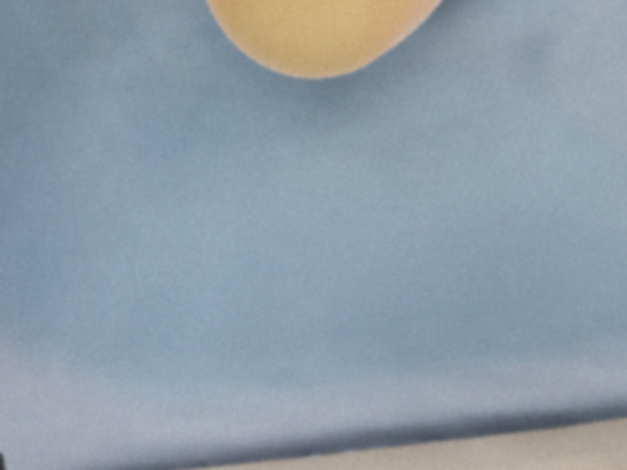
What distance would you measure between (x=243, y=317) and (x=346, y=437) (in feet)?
0.062

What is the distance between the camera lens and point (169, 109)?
0.168 meters

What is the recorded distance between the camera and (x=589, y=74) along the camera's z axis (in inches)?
5.97

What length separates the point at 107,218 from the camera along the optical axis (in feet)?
0.517

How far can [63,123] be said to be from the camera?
0.159 metres

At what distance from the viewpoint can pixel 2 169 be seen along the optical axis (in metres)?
0.150

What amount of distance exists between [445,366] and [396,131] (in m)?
0.034

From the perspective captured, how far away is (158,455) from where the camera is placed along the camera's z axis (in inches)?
5.92

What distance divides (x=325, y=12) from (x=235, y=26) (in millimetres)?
10

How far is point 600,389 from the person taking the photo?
0.132m

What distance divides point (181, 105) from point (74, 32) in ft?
0.055

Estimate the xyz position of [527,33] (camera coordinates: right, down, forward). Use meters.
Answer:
(0.027, -0.025, 0.157)

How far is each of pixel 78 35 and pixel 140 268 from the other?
3.1 centimetres

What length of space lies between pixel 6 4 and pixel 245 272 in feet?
0.138

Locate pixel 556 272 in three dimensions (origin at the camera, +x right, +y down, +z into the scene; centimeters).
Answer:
(2.7, 0.4, 13.8)

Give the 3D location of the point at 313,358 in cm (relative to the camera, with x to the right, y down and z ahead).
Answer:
(0.0, 1.4, 14.3)

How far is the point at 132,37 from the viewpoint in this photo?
167 mm

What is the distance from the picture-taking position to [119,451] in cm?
15.1
